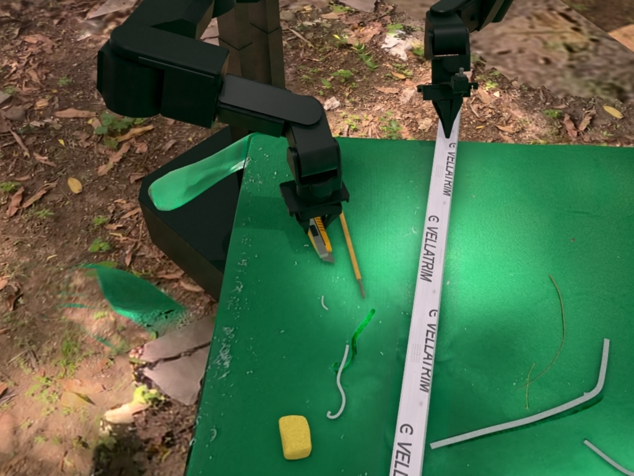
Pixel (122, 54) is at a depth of ninety-one centimetres.
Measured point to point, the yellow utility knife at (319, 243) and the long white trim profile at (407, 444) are thirty-seven centimetres apart.
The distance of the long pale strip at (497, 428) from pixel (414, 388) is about thirteen centimetres.
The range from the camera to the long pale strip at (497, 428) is ninety centimetres.
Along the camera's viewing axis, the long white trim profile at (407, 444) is eighty-six centimetres out.
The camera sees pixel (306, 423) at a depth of eighty-nine centimetres.
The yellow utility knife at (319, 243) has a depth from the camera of one hundred nine centimetres.
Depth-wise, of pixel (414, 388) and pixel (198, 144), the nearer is pixel (414, 388).
